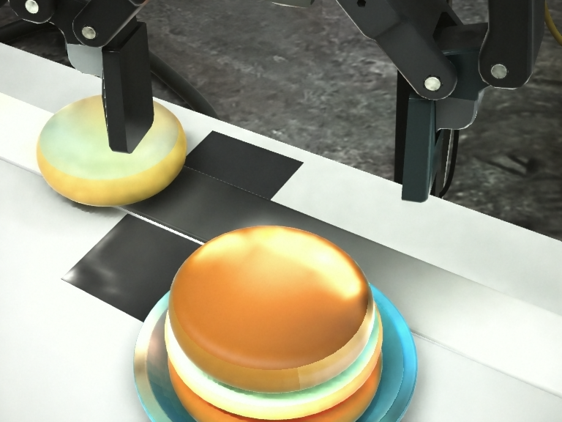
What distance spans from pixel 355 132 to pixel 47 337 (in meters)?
1.368

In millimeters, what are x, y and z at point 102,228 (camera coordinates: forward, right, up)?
(452, -73, -7)

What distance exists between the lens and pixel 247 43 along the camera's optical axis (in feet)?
6.372

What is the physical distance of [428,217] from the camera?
451 millimetres

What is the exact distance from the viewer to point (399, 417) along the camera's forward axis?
360 millimetres

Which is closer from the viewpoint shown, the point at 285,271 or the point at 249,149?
the point at 285,271

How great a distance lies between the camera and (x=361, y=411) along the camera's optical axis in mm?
364

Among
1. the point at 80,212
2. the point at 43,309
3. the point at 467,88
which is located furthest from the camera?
the point at 80,212

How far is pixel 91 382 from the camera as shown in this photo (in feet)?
1.291

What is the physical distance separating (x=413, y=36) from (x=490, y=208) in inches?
53.18

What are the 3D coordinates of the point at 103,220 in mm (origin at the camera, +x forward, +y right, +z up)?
(455, -73, -4)

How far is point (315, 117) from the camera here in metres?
1.783

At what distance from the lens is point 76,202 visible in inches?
18.27

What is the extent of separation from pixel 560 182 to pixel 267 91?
0.500 metres

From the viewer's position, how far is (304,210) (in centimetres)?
45.6

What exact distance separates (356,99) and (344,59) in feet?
0.371

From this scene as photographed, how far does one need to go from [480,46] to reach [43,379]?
0.199m

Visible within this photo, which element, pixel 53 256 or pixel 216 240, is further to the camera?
pixel 53 256

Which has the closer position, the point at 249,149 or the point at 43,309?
the point at 43,309

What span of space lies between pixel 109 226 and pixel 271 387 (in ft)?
0.460

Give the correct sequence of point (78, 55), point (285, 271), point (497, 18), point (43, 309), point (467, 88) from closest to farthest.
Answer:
point (497, 18)
point (467, 88)
point (78, 55)
point (285, 271)
point (43, 309)

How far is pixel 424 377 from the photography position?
15.38 inches

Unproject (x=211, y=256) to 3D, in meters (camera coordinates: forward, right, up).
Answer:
(0.367, -0.023, -0.015)
